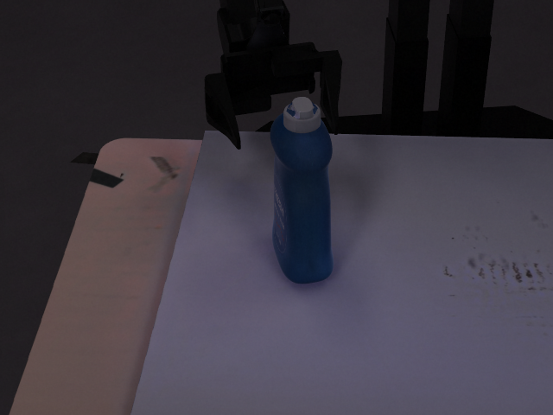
I'm wondering how far the blue plastic bottle near 295,188 is from pixel 476,118.
=> about 73 cm
From where this photo was taken, how far away is pixel 293,103?
=> about 90 cm
How far away from the viewer does pixel 476,118 sit?
=> about 158 cm
I'm checking: the blue plastic bottle near 295,188 further than 160 cm from the camera? Return a boolean.
=> false
Checking: how far is pixel 454,132 from pixel 473,96?
=> about 7 cm
Say which is nearer to the lens: pixel 473,96 or pixel 237,14.
=> pixel 237,14
Has pixel 454,132 got more than 300 cm of space between it and the camera? Return a boolean.
=> false
